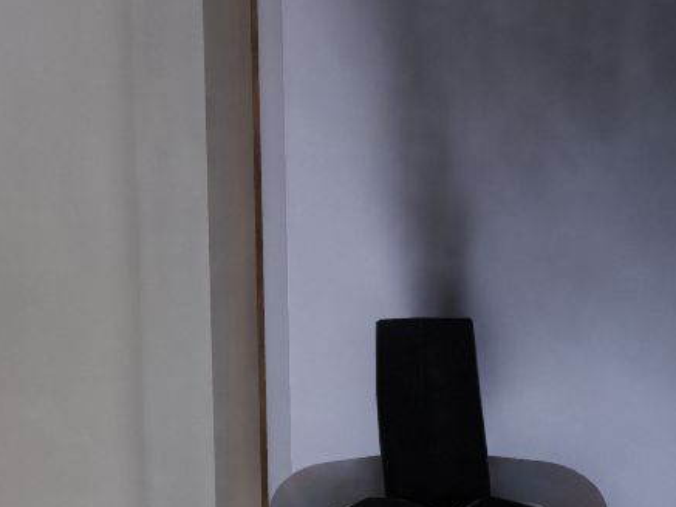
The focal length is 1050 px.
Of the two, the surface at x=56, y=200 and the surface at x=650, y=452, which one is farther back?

surface at x=56, y=200

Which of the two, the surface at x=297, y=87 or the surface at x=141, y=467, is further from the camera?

surface at x=141, y=467

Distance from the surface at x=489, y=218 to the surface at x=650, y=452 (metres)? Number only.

0.038

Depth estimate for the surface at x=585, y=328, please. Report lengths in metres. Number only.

0.138

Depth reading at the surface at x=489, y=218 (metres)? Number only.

0.145

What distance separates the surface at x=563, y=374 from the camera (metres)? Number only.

0.141

